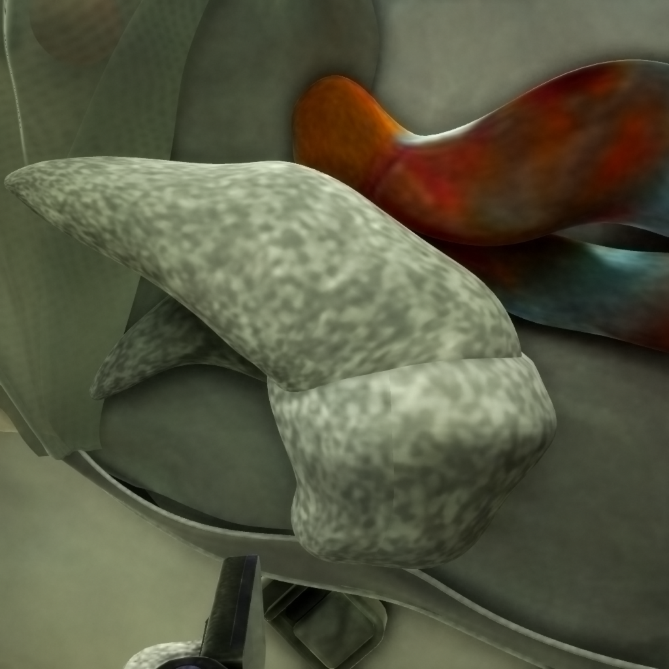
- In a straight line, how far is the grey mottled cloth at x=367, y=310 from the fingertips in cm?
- 6.4 cm
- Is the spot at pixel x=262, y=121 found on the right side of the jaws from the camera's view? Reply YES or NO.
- NO
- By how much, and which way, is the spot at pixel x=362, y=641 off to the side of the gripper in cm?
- 1.7 cm left
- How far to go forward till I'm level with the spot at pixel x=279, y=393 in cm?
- 4.7 cm
